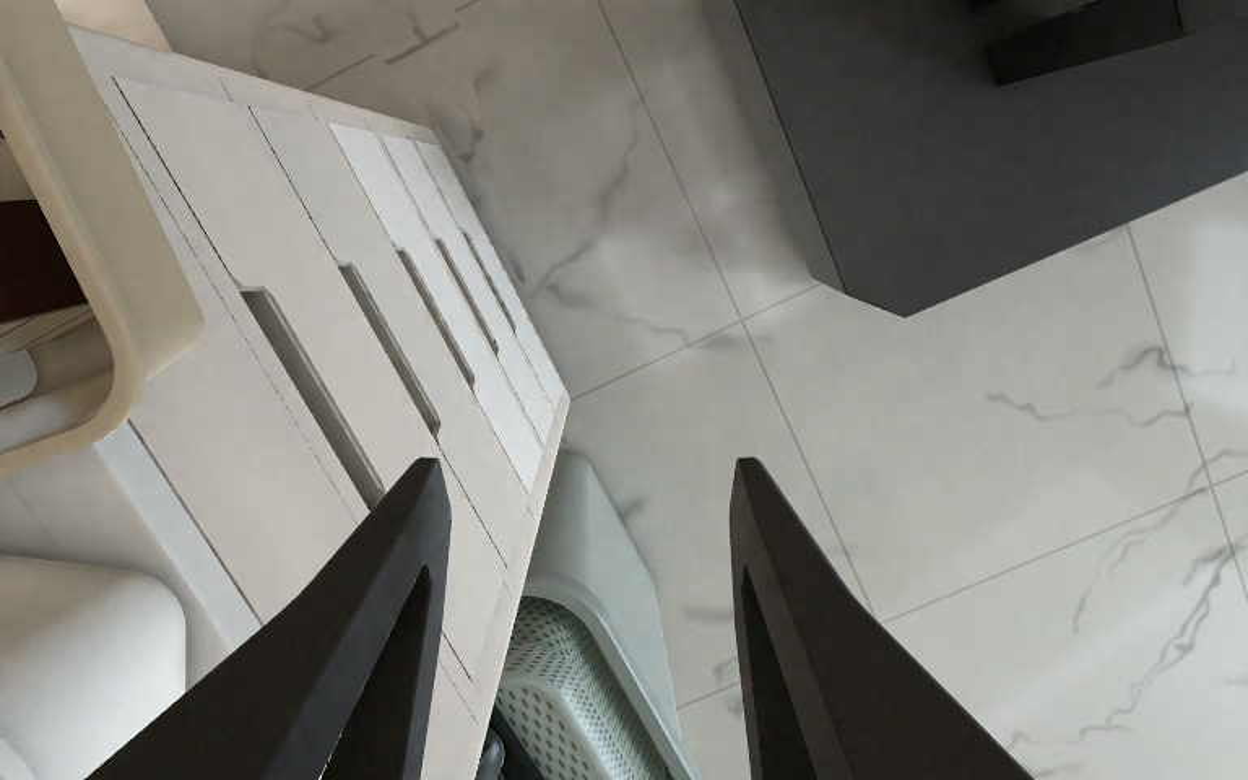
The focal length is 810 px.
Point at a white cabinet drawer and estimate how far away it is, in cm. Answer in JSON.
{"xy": [366, 150], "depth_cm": 85.3}
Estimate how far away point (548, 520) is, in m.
1.05
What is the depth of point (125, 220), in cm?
27.1
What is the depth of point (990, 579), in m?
1.45
